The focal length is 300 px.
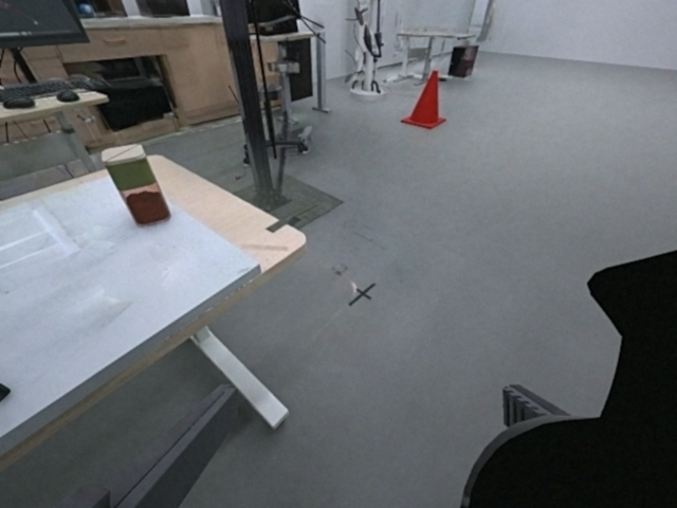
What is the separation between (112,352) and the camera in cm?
35.1

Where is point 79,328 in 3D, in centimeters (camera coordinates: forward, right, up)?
(37.6, -32.9, -9.5)

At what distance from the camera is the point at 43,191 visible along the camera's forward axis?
67.2cm

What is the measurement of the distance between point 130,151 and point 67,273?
0.697ft

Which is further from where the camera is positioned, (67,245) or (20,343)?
(67,245)

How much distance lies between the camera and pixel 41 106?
1.189 metres

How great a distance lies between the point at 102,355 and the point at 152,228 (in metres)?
0.259

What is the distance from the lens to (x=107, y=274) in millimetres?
448

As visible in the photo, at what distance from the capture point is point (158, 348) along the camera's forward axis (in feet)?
1.262

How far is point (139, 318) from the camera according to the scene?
38.9 cm

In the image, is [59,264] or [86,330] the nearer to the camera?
[86,330]

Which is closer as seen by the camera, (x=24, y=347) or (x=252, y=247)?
(x=24, y=347)

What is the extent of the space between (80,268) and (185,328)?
8.35 inches

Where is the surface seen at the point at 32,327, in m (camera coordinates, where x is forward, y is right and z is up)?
(0.376, -0.390, -0.094)

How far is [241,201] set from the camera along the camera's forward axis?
0.646m

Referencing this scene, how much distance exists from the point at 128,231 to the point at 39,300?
16.4 centimetres

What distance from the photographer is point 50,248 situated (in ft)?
1.618
